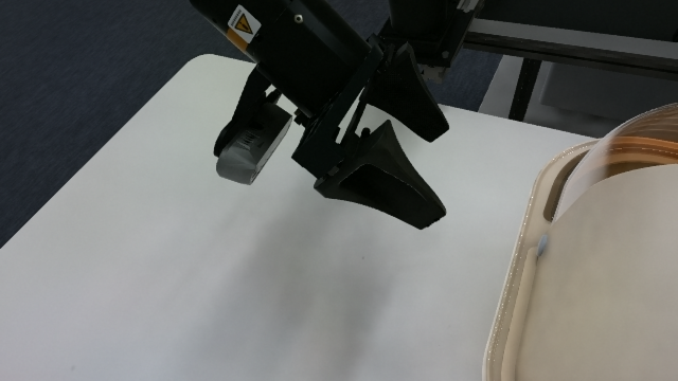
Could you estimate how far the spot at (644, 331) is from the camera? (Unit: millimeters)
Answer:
135
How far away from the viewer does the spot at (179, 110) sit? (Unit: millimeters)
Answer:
627
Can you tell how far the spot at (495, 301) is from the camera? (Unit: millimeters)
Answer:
369
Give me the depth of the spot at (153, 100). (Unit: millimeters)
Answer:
657
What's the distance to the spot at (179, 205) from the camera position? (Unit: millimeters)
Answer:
512
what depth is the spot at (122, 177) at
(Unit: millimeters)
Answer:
563
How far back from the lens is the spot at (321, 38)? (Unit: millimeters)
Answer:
212
